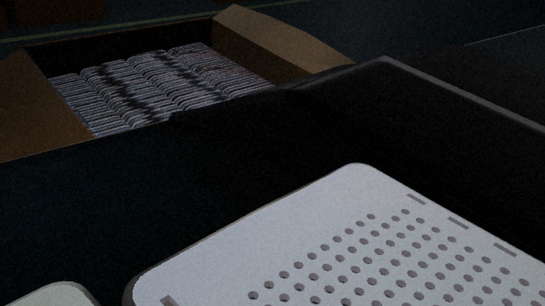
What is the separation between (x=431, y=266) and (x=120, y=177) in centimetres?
21.4

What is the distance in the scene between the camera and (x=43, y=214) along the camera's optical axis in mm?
280

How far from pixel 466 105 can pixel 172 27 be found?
2.393 ft

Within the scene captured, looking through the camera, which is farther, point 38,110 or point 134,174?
point 38,110

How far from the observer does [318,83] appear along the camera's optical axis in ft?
1.42

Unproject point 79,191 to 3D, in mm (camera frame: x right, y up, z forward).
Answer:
(-116, -23, 300)

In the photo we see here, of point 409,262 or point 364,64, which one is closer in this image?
point 409,262

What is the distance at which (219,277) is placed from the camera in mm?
150

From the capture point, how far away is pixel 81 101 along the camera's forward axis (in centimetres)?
80.0

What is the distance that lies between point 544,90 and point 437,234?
1.261 feet

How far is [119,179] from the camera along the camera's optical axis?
314mm

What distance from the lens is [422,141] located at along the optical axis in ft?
1.19

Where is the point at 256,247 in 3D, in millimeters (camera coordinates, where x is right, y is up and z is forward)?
(-5, -31, 162)

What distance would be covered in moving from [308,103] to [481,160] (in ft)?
0.44

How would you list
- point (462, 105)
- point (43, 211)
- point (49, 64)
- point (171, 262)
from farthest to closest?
1. point (49, 64)
2. point (462, 105)
3. point (43, 211)
4. point (171, 262)

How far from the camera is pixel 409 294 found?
0.15 metres

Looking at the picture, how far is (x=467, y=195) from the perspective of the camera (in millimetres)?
310
